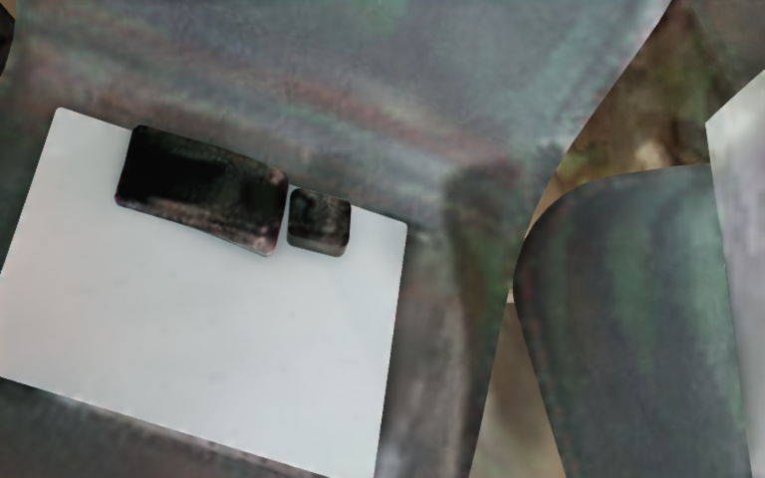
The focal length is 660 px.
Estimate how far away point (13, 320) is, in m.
0.458
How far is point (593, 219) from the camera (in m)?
0.562
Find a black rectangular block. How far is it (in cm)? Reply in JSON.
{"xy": [198, 199], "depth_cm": 49.4}
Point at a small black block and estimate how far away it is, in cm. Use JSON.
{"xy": [315, 226], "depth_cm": 47.8}
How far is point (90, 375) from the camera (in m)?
0.456
